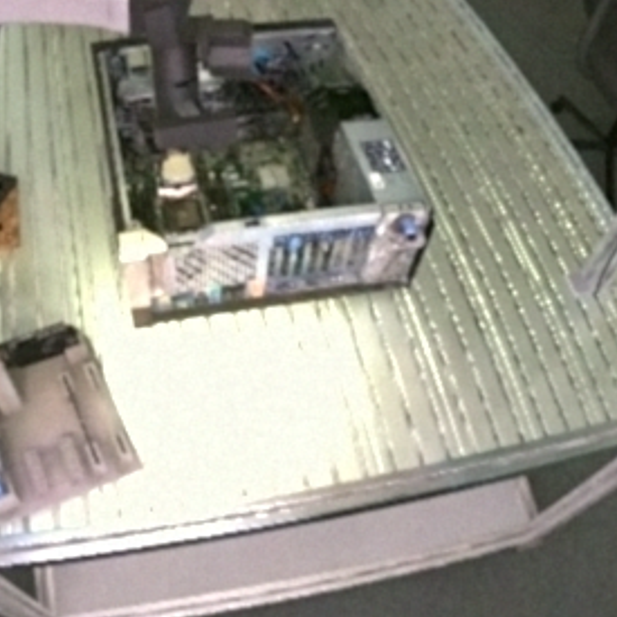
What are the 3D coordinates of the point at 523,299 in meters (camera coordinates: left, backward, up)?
(-0.346, -1.080, 0.019)

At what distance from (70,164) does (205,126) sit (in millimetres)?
478

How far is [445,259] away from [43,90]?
0.802 m

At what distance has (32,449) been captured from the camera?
0.818m

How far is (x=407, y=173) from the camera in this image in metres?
0.953

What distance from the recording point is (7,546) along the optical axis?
76.5cm

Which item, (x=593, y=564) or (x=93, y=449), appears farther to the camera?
(x=593, y=564)

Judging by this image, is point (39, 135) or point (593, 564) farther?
point (593, 564)

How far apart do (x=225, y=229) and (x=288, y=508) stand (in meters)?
0.359

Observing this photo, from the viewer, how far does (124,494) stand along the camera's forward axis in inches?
32.52

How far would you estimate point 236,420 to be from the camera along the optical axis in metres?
0.904

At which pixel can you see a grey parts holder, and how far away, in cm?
(25, 420), 85.2 cm

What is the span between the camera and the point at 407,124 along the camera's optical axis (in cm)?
127.2

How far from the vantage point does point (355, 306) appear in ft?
3.374

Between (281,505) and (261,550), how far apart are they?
26.67 inches

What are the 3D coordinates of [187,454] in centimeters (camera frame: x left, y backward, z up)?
(15.4, -86.8, -18.8)

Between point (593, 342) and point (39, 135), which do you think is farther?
point (39, 135)

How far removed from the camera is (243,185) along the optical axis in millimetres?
1099
